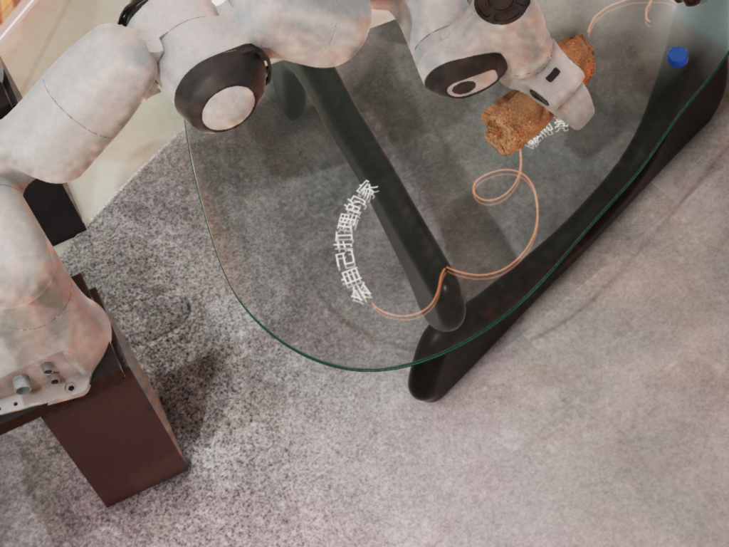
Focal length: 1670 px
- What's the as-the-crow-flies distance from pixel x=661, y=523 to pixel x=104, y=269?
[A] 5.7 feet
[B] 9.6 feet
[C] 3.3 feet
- [C]
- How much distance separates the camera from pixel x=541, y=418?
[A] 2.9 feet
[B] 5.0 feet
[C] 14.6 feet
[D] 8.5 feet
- [D]
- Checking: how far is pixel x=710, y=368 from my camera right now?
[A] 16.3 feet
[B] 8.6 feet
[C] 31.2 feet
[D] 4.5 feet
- [B]
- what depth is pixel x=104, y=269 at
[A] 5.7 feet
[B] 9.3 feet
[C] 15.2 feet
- [B]
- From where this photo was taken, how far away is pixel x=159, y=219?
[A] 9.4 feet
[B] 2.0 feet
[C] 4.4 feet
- [A]
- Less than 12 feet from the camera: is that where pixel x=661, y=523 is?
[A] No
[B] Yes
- [B]
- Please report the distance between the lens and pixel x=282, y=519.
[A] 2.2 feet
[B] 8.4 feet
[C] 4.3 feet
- [B]
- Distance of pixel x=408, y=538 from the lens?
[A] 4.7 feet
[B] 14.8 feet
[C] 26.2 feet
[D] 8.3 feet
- [D]
